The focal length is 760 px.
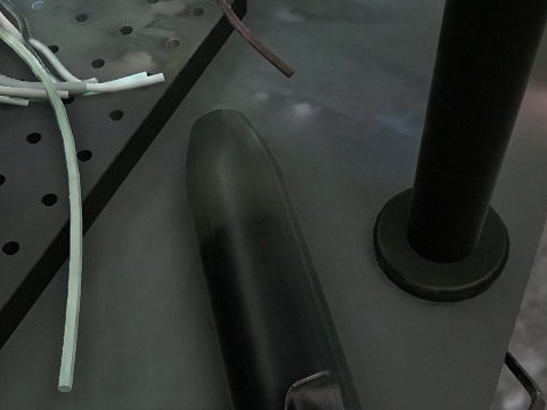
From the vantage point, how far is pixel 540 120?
13.33 inches

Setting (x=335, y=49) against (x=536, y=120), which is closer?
(x=536, y=120)

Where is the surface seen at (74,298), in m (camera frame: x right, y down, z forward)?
(-0.070, 0.033, 0.265)

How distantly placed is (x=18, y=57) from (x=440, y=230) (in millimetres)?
211

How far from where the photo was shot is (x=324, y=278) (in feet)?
0.95

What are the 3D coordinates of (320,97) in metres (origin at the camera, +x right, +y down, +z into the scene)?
(0.022, -0.050, 0.352)

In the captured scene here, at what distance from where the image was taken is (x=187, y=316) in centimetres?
28.2

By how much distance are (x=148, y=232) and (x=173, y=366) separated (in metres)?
0.06

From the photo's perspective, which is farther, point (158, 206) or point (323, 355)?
point (158, 206)

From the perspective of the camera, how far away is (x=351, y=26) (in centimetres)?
38.2

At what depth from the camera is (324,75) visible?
36.1 cm

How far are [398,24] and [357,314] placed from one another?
6.66 inches

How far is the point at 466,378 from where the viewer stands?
0.866 ft

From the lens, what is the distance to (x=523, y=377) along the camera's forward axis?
0.959 ft

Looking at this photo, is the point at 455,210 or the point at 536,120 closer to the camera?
the point at 455,210

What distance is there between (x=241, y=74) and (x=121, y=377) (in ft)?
0.53

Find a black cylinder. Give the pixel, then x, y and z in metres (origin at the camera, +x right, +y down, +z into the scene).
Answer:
(239, 248), at (-0.011, 0.015, 0.253)

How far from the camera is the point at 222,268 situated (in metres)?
0.25
